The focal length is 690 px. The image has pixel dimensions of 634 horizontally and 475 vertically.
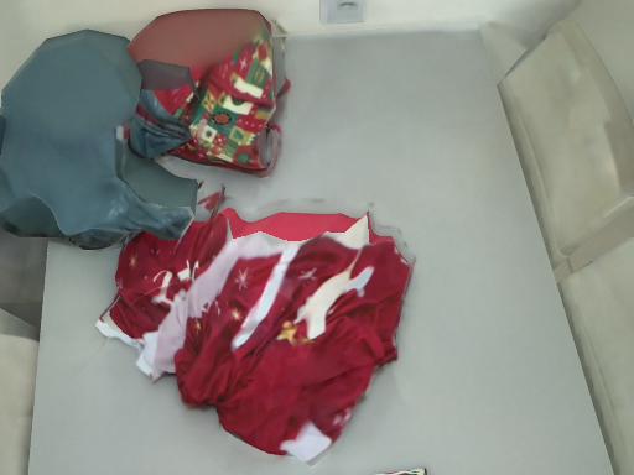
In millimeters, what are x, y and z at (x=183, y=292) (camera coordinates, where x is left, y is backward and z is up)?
(238, -1234, -99)

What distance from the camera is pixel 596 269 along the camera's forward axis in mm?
1275

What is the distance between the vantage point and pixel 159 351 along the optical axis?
1224 mm

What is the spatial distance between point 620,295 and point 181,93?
91.8cm

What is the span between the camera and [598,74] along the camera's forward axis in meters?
1.386

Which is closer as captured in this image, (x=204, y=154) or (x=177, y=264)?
(x=177, y=264)

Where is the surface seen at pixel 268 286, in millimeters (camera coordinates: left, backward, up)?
(83, -1164, -83)

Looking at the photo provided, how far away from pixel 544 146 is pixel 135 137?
2.843 ft

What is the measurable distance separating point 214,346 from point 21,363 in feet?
1.148

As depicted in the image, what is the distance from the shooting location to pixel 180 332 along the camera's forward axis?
1.207 m

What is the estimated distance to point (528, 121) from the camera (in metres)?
1.545

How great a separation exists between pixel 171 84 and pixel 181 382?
0.605 m

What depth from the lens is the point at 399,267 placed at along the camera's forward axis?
4.254ft

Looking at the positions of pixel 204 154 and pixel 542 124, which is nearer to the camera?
pixel 204 154

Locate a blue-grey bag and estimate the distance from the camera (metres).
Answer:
[97,130], 1.293 metres

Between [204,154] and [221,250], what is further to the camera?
[204,154]

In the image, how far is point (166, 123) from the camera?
137.4 centimetres

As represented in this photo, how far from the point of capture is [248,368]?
3.799 feet
